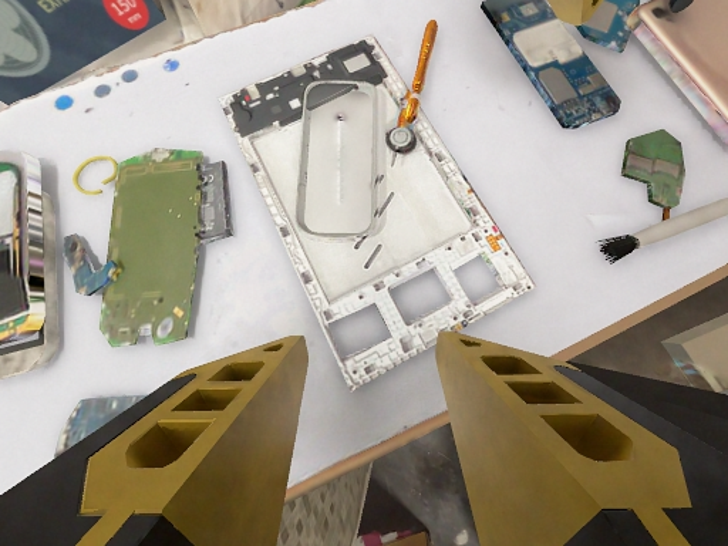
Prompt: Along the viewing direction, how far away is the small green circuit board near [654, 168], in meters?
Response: Around 0.165 meters

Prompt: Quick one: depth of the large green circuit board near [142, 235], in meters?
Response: Around 0.152 meters

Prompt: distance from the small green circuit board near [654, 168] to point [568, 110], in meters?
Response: Around 0.068 meters

